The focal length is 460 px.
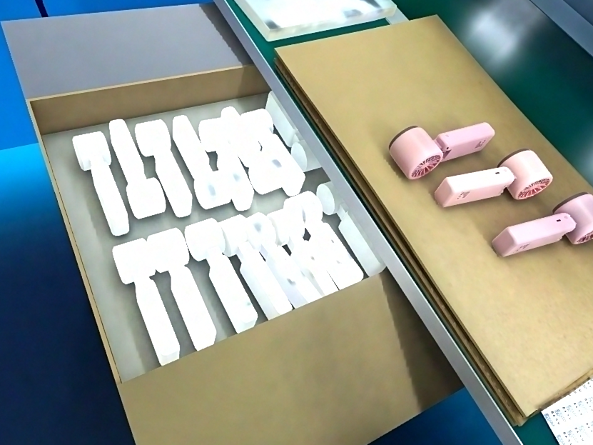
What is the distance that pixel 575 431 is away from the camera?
1.818ft

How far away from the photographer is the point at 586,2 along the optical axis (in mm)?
1251

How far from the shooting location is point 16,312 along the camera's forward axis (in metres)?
1.220

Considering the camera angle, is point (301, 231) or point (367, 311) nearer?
point (367, 311)

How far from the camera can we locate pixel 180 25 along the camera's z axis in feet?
2.968

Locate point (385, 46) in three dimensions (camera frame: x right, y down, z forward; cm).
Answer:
(16.6, -32.6, 84.8)

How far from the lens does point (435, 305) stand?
602 millimetres

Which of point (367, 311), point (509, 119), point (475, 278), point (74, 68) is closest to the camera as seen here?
point (475, 278)

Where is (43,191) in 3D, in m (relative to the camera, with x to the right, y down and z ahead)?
(-0.790, -0.096, 1.427)

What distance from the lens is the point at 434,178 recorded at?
69.8cm

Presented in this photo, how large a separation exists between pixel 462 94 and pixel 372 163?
0.282 m

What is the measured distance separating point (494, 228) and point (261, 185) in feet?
1.216

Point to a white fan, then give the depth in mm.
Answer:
(95,149), 717 mm

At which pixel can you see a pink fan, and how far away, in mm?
[523, 182], 673 mm

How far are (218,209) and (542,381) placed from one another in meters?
0.522

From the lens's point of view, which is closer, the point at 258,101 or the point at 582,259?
the point at 582,259

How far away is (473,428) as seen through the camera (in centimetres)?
133.9

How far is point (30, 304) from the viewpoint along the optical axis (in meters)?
1.239

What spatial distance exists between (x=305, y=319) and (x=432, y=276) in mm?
176
